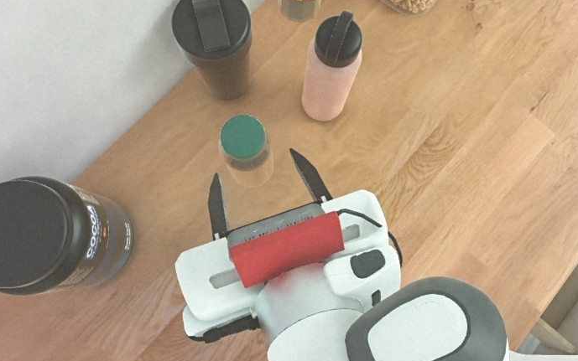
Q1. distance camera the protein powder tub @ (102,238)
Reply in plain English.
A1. Seen from the camera, the protein powder tub @ (102,238) lies at a depth of 25.5 inches.

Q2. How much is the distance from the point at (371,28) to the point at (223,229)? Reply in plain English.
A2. A straight line from the point at (371,28) to the point at (223,229) would be 19.1 inches long.

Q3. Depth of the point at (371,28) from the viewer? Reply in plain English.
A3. The point at (371,28) lies at roughly 33.5 inches from the camera.

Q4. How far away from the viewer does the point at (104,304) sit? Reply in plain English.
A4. From the viewpoint of this photo, the point at (104,304) is 30.8 inches away.

